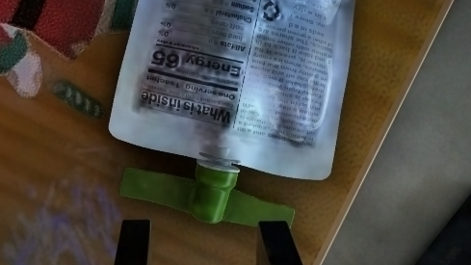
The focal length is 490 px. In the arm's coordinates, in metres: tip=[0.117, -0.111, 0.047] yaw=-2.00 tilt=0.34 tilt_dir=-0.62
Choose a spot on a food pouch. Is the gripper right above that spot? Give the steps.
Food pouch: at (267, 57)
Spot straight below the gripper: (186, 205)
Gap right in the picture: about 0.027 m
Gap up in the picture: about 0.053 m
Picture right, in the arm's axes = (cos(yaw), sin(yaw)) = (cos(-2.00), sin(-2.00)) = (-0.416, -0.909)
Picture up, in the arm's axes = (-sin(yaw), cos(yaw)) = (0.909, -0.416)
Move = gap right * picture right + gap up * picture up = 0.027 * (-0.416, -0.909) + 0.053 * (0.909, -0.416) = (0.037, -0.047) m
Goal = tip + move = (0.117, -0.111) + (0.037, -0.047) = (0.154, -0.158) m
Distance to move = sqrt(0.037^2 + (-0.047)^2) = 0.060 m
Lined up (within 0.02 m)? 0.060 >= 0.02, so no
